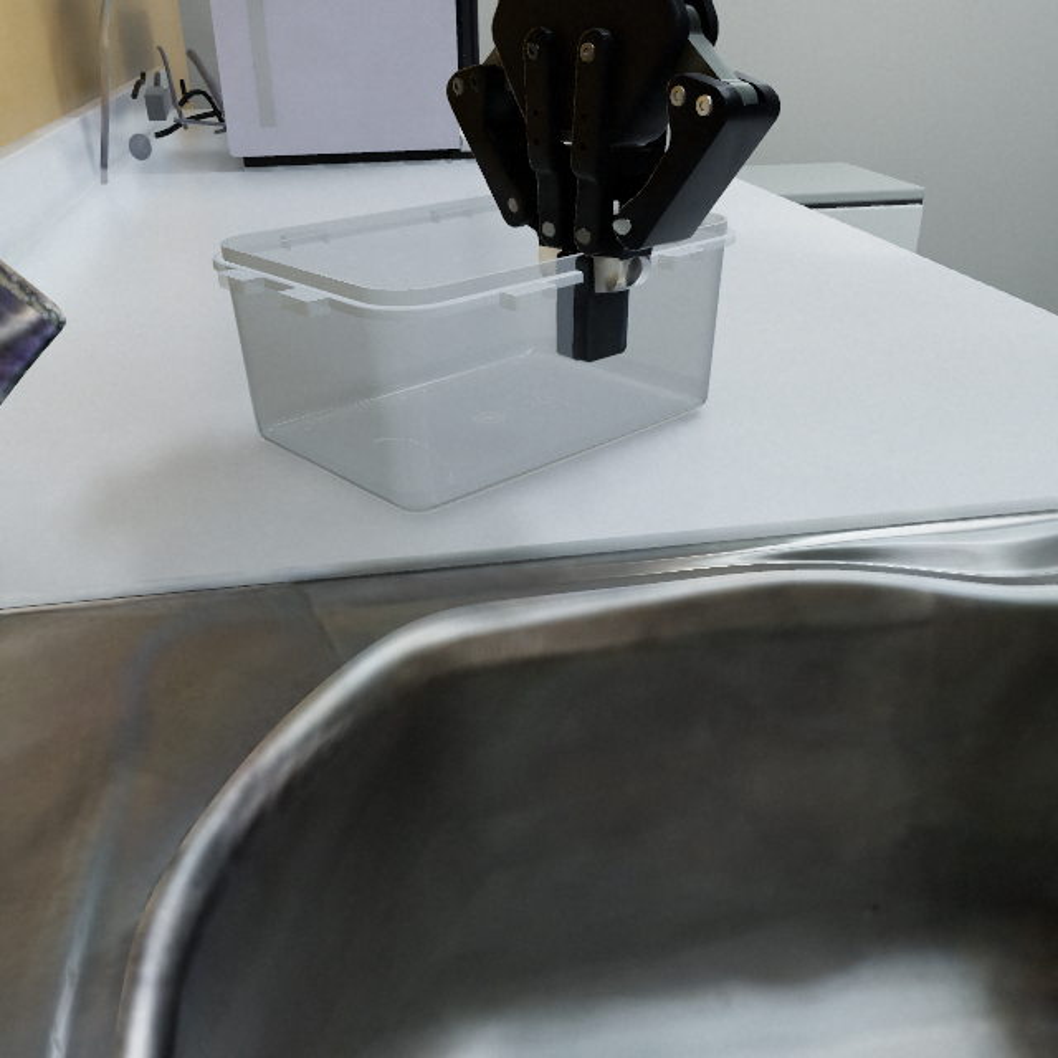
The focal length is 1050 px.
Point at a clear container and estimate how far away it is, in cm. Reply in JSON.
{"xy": [445, 381], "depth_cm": 34.0}
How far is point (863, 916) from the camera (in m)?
0.394
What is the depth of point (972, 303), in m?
0.603
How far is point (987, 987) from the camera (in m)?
0.404
